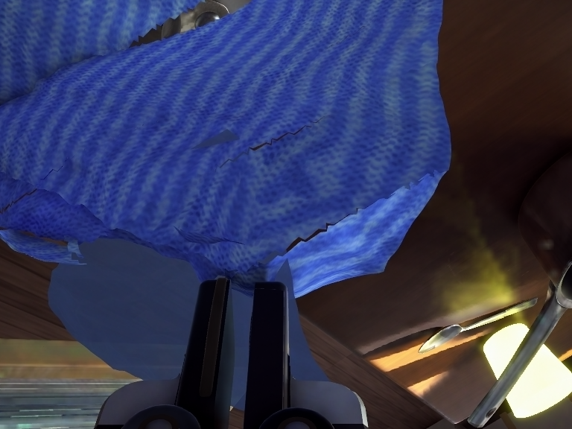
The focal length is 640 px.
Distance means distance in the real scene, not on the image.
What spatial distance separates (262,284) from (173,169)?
0.126 ft

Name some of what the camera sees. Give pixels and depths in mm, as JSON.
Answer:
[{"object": "spoon", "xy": [434, 338], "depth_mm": 691}, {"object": "metal pot", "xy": [544, 239], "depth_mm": 528}]

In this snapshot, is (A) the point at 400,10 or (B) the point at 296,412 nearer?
(B) the point at 296,412

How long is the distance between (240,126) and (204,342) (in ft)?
0.178

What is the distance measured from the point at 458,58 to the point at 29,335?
149.7cm

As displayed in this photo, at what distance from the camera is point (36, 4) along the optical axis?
0.169m

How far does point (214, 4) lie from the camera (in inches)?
8.95

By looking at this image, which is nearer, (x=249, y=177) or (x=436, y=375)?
(x=249, y=177)

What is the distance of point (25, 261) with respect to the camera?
1438 mm

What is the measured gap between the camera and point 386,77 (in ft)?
0.455

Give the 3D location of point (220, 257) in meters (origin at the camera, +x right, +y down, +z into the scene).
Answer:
(-0.014, 0.009, 0.133)

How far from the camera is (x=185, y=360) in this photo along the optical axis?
108 millimetres

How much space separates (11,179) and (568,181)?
1.489 feet

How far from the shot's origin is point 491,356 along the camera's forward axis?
0.752 metres

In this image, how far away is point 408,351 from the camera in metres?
0.703

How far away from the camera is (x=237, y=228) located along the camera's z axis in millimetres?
133

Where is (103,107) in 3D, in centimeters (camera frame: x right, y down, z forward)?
(-4.7, -2.8, 16.5)

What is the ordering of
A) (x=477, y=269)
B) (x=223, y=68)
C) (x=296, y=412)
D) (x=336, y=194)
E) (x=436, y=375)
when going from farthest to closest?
(x=436, y=375) → (x=477, y=269) → (x=223, y=68) → (x=336, y=194) → (x=296, y=412)
